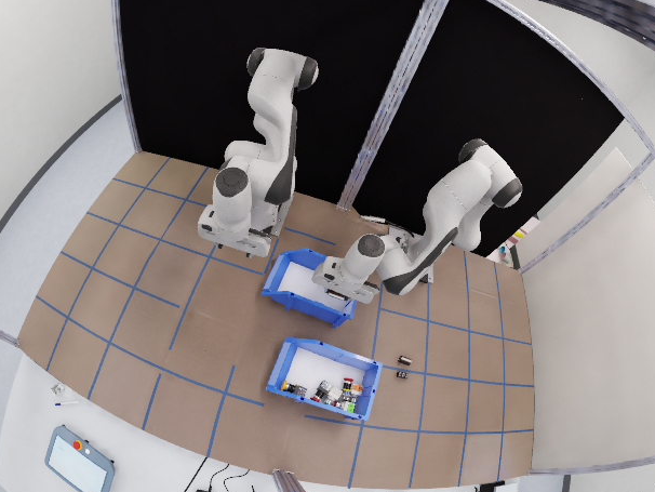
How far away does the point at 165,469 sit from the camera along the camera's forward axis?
661 mm

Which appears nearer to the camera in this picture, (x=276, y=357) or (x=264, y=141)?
(x=276, y=357)

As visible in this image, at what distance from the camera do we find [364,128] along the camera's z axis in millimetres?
1078

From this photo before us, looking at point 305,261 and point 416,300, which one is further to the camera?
point 416,300

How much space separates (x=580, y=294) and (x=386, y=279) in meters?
1.17

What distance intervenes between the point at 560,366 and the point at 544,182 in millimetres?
913

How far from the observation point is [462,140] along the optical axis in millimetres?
1017

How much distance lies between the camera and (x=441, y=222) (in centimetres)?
67.6

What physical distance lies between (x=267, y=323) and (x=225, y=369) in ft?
0.75

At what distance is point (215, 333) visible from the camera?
0.93m

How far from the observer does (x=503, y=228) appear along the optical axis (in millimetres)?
1337

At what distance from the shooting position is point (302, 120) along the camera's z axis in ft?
3.62

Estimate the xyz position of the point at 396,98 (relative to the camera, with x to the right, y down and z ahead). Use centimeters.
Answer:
(23.7, -50.7, 87.7)

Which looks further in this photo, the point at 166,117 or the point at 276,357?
the point at 166,117

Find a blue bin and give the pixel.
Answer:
(285,297)

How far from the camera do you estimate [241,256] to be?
3.675 feet

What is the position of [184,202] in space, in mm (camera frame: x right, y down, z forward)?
(-655, -199, 1186)

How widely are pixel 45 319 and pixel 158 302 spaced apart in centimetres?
54.6
